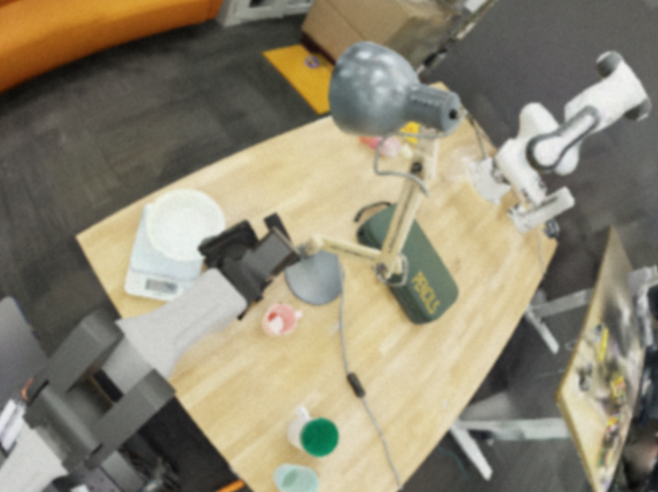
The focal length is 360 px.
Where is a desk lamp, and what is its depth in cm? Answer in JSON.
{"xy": [390, 97], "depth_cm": 41.5}
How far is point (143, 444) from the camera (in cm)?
115.1
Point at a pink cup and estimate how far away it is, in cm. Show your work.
Pixel: (280, 320)
Opposite edges: (265, 313), (294, 326)
Size in pixels = √((294 - 265)² + (326 - 313)²) = 32 px
Real size ≈ 6.6 cm
Distance = focal length · real size / size in pixels = 360 · 6.6 / 32 = 74.2 cm
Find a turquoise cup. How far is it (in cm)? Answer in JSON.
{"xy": [303, 478], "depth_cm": 64.8}
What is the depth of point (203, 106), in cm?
173.2
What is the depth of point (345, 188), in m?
0.933
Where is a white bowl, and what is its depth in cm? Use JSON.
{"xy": [166, 229], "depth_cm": 70.3}
